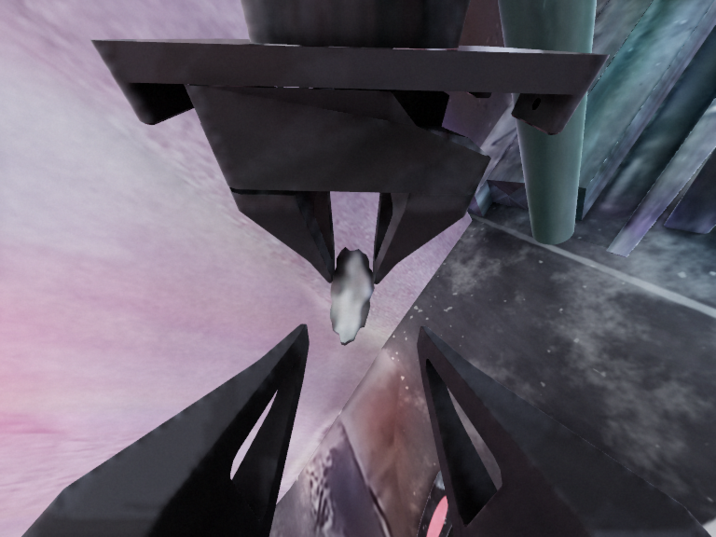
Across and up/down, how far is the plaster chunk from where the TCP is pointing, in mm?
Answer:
left: 4 / up: 11
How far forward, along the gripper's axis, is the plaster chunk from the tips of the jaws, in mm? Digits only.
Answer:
26
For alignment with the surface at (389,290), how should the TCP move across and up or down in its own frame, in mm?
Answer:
right: 42 / down: 108
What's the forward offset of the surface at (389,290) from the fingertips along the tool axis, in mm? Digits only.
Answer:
197
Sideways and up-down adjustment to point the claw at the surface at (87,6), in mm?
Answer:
left: 152 / up: 150
